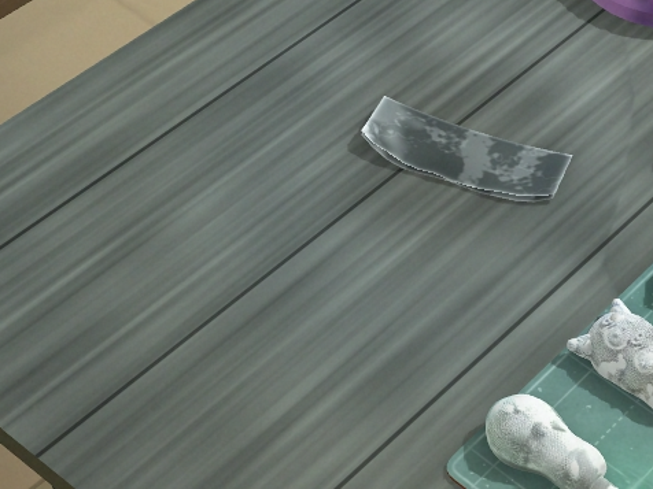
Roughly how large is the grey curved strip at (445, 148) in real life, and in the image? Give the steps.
Real size ≈ 15.2 cm
Edge pixels: (366, 123), (559, 184)
Size in pixels = sqrt((559 - 366)^2 + (184 - 123)^2) = 202 px
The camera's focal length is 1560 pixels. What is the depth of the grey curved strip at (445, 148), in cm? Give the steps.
Distance from the camera = focal length * real size / size in pixels = 1560 * 15.2 / 202 = 117.4 cm
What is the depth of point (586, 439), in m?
0.991
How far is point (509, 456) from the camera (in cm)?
96.6
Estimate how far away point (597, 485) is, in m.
0.957
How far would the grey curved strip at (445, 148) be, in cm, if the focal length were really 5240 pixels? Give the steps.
Distance from the camera = focal length * real size / size in pixels = 5240 * 15.2 / 202 = 394.3 cm
